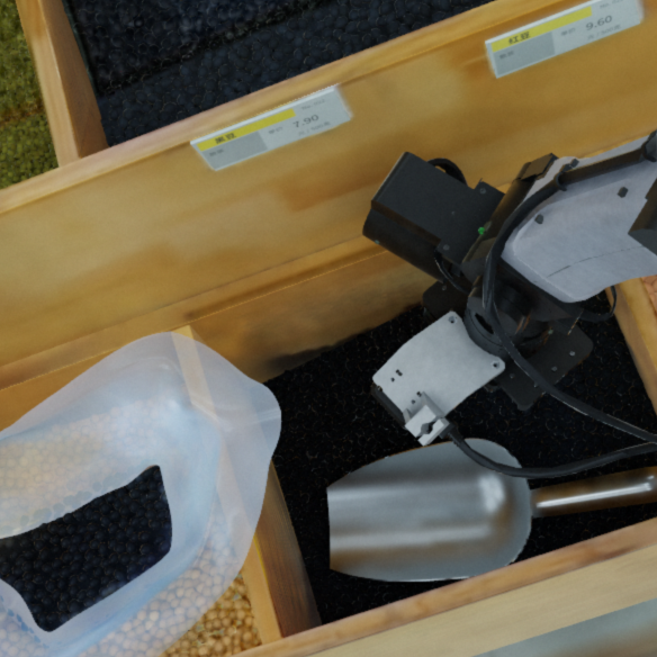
estimated 3D distance, the surface at <578, 257> to the translucent plastic bag at <147, 468> = 41.3 cm
range to the translucent plastic bag at <147, 468> = 99.1 cm
depth at the silver metal scoop at <439, 505> = 106.2 cm
